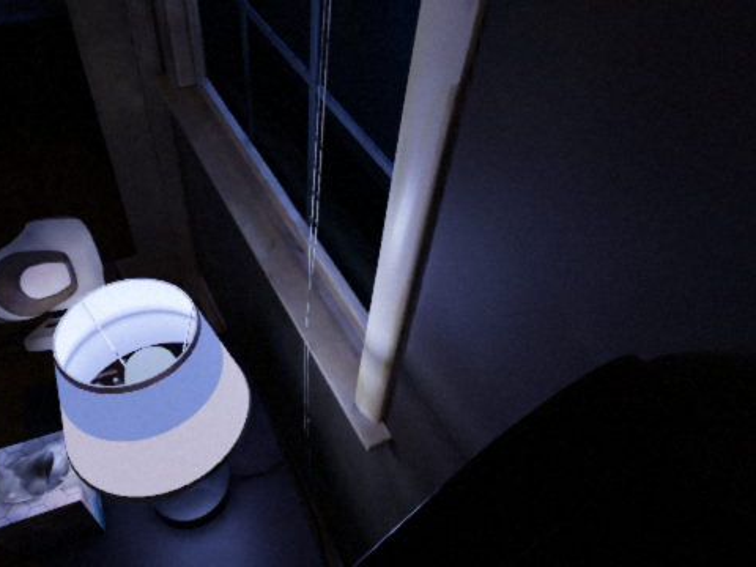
How wide is the table lamp at (125, 444)?
1. 15 inches
2. 8 inches
2
How far off is the patterned tissue box from whoever took this picture?
1. 29 inches
2. 95 inches
3. 16 inches
4. 53 inches
1
For the log: distance between the table lamp at (125, 444) and the patterned tissue box at (18, 493)?
1. 11 inches
2. 24 inches
3. 16 inches
1
What's the distance from my viewpoint to the table lamp at (125, 444)?
1. 42 inches
2. 23 inches
2
